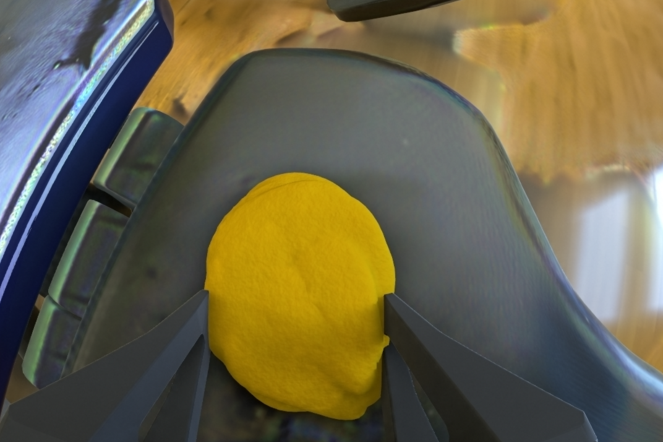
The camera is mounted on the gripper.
The estimated width of the yellow cloth at pixel <280, 274> is 2.2in.
